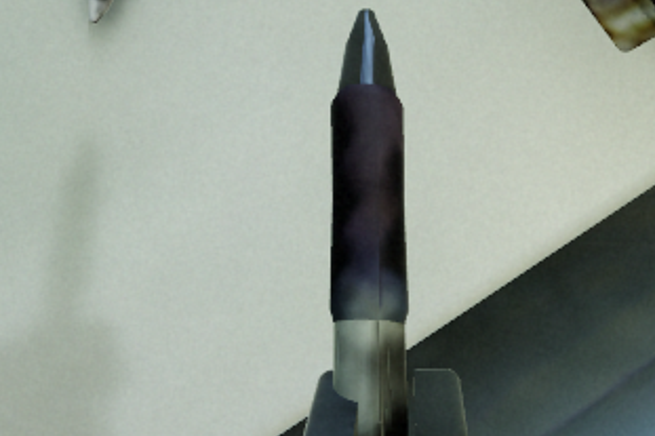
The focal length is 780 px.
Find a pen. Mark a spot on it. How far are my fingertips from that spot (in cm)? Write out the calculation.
Where the fingertips would meet: at (387, 434), depth ≈ 11.4 cm
Pen: at (356, 333), depth ≈ 10.3 cm
Forward = object depth − fingertip depth = 10.3 − 11.4 = -1.1 cm
Right of the fingertips ≈ -0.4 cm
Down from the fingertips ≈ -1.7 cm
Straight-line distance = √(forward² + right² + down²) = √((-1.1)² + (-0.4)² + (-1.7)²) = 2.1 cm
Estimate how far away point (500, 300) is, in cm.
76.9
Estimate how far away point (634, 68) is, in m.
0.297
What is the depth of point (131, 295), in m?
0.268
